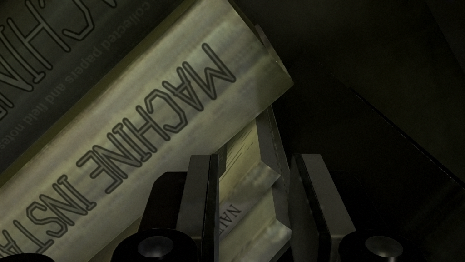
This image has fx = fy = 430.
| EE-frame delta to the spot at pixel (175, 70) | Left 0.9 inches, up 0.8 inches and forward 1.5 inches |
| the spot at pixel (94, 143) L/R of the fingertips | Left |
| lateral correction for the spot at pixel (26, 31) | Left 2.6 inches |
| gripper advance to level with the spot at pixel (94, 143) | 1.4 inches |
